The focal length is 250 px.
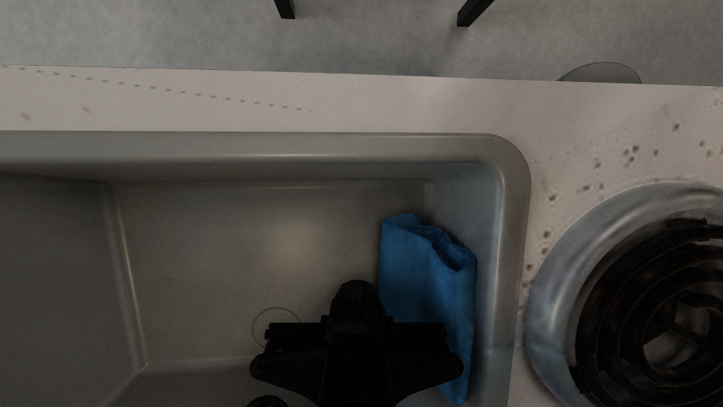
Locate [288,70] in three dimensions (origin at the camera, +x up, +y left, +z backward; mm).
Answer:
(349, 192, -649)

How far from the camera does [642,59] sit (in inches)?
28.49

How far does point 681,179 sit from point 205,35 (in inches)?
33.29

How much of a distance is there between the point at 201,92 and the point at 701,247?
0.225m

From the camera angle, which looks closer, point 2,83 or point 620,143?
point 2,83

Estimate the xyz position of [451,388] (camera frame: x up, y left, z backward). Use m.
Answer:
(-0.108, -0.052, -0.144)

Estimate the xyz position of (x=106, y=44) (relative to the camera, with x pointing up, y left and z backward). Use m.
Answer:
(0.389, 0.623, -0.605)

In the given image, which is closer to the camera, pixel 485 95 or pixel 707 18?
pixel 485 95

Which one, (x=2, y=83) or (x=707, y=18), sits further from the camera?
(x=707, y=18)

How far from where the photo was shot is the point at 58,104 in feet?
0.309

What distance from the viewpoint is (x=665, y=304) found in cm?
12.3

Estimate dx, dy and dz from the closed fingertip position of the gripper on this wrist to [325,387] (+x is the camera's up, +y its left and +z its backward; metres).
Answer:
(-0.005, 0.012, 0.085)

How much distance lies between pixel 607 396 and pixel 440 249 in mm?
100

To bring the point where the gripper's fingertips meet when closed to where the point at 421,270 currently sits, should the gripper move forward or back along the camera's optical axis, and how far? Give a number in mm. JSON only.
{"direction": "back", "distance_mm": 20}

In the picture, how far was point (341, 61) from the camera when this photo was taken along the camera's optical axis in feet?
2.153

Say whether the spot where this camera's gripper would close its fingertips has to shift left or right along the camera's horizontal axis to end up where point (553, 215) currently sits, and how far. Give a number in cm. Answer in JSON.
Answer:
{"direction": "right", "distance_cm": 9.5}

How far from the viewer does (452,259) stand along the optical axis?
143 mm

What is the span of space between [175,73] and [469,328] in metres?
0.180

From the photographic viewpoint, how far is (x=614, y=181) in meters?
0.119

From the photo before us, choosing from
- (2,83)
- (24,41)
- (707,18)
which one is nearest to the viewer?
(2,83)

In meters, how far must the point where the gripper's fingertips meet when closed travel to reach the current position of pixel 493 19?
0.829

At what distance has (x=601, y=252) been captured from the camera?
11.1cm

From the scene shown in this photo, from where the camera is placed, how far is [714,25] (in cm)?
72.4

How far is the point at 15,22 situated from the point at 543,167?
1092 mm

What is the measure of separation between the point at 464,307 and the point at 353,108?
0.377 ft

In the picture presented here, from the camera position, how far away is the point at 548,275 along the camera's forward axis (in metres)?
0.119

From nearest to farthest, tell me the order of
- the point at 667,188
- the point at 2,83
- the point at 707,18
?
the point at 2,83, the point at 667,188, the point at 707,18
